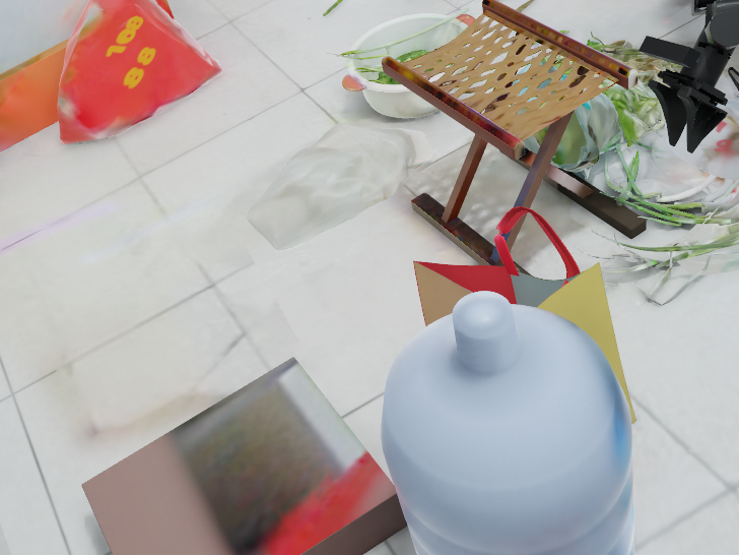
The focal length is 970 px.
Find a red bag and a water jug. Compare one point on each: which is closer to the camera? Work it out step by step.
Red bag: pixel (106, 89), depth ≈ 212.2 cm
Water jug: pixel (509, 476), depth ≈ 92.4 cm
Depths: 92.4 < 212.2
Closer to the camera: water jug
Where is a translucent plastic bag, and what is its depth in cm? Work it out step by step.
Position in the image: (333, 199)
Edges: (250, 225), (416, 131)
Size in the image = √((416 - 250)² + (225 - 131)²) = 191 px
Physical size ≈ 36.7 cm
Distance from the camera = focal length × physical size / size in the image = 970 × 36.7 / 191 = 186.4 cm
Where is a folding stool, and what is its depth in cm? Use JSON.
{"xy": [495, 104], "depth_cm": 142.4}
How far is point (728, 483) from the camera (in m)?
1.249
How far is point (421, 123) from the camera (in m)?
1.933
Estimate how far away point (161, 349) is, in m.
1.701
